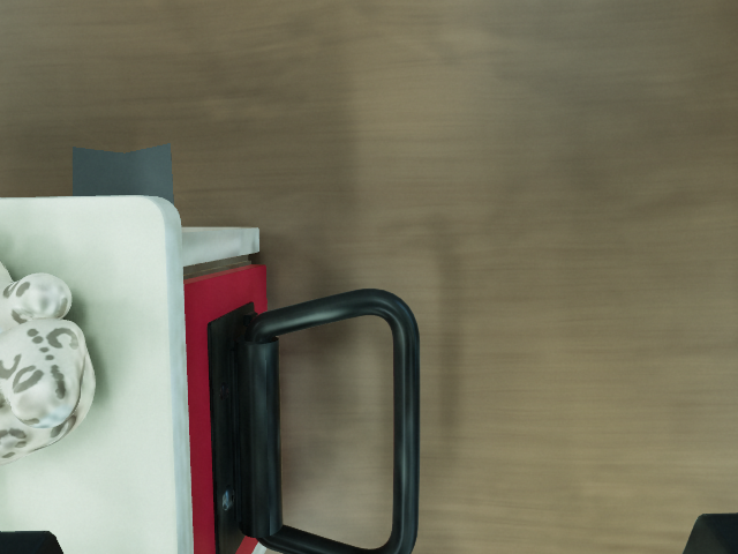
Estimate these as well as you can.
**Quick one: depth of the point at (x=458, y=99)? (in millimeters)**
238

**Quick one: depth of the point at (x=13, y=361)? (in millimeters)**
133

**Quick one: depth of the point at (x=103, y=150)? (in millimeters)**
258

**Quick one: depth of the point at (x=246, y=107)? (in millimeters)**
249

**Quick one: depth of the point at (x=128, y=311)? (in millimeters)**
156

**Quick one: depth of the point at (x=631, y=203)? (in millimeters)**
234

